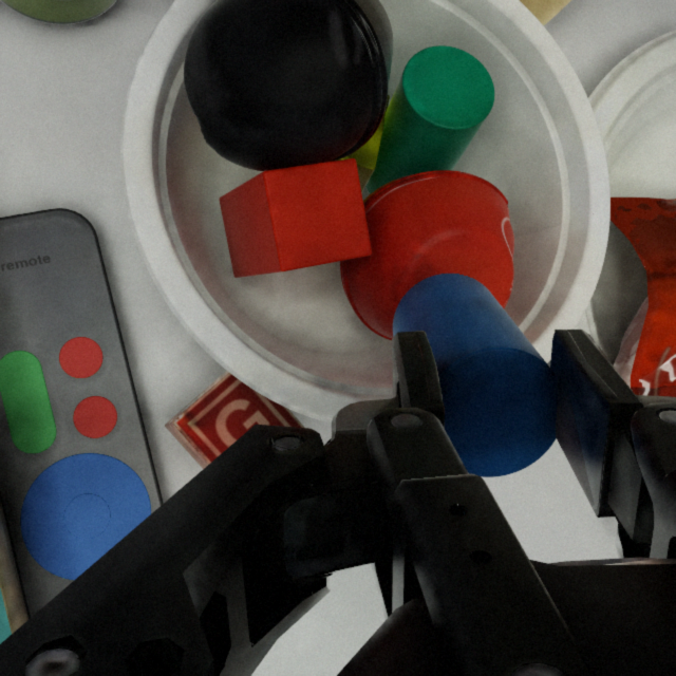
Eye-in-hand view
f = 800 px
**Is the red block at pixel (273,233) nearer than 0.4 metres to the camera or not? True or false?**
true

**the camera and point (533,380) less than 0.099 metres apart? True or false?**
false

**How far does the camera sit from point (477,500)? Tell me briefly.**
It's roughly 0.097 metres from the lens.

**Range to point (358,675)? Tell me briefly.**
Around 0.081 metres.

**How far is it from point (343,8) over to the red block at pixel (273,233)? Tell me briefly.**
Looks like 0.062 metres.

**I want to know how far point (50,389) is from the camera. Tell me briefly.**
0.252 metres or so.

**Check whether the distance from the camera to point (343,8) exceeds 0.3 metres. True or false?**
false

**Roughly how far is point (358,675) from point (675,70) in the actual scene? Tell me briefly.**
Roughly 0.320 metres in a straight line.

